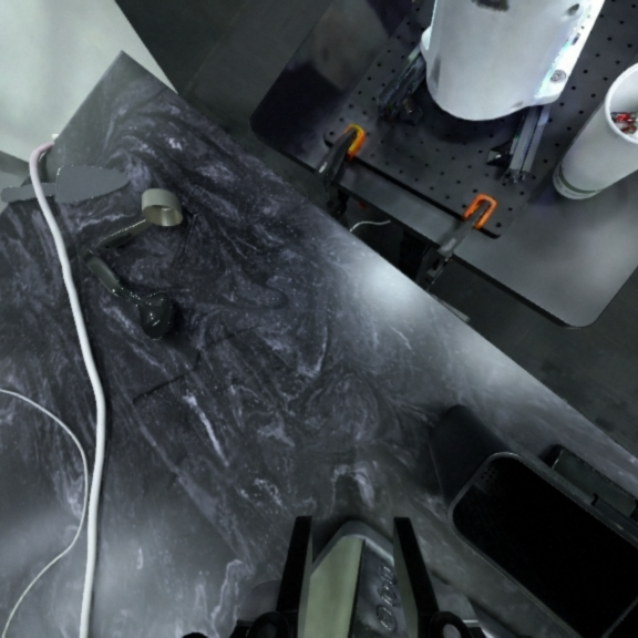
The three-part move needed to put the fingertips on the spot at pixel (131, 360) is 0.283 meters to the left, 0.033 meters up and 0.222 meters forward.
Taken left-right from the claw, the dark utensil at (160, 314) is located 0.242 meters to the left.
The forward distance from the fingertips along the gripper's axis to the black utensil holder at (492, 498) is 0.116 meters.
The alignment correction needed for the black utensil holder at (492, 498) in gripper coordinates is 0.135 meters to the right and 0.074 meters down.
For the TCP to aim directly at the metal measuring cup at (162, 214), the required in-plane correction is 0.244 meters to the left and 0.227 meters up.
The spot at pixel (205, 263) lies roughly 0.327 meters from the fingertips.
